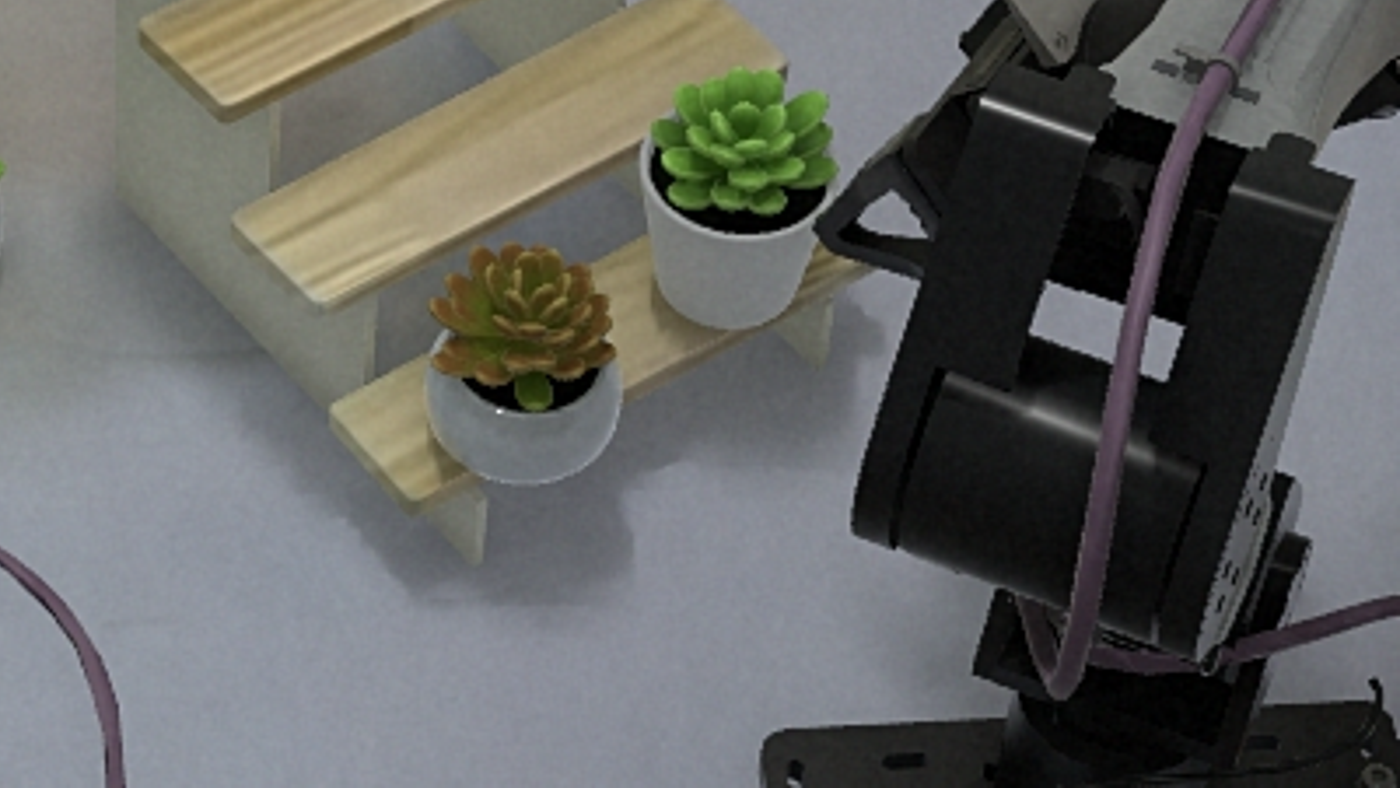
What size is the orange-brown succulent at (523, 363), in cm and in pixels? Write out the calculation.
Real size ~ 7.8 cm
Edge pixels: (523, 248), (523, 483)
Size in pixels = 483 - 248 = 235 px
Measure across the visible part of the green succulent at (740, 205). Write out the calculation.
Real size ~ 8.9 cm
Edge pixels: (740, 66), (740, 329)
Size in pixels = 329 - 66 = 263 px
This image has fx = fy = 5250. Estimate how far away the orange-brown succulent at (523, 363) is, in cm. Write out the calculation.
Depth = focal length * real size / size in pixels = 5250 * 7.8 / 235 = 174.3 cm
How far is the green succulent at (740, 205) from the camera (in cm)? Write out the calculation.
Depth = focal length * real size / size in pixels = 5250 * 8.9 / 263 = 177.7 cm
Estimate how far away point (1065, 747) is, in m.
1.559
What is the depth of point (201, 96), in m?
1.712
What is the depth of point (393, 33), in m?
1.733
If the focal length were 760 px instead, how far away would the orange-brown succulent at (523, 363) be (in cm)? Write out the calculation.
Depth = focal length * real size / size in pixels = 760 * 7.8 / 235 = 25.2 cm
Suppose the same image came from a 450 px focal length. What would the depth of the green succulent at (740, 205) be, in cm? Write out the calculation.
Depth = focal length * real size / size in pixels = 450 * 8.9 / 263 = 15.2 cm
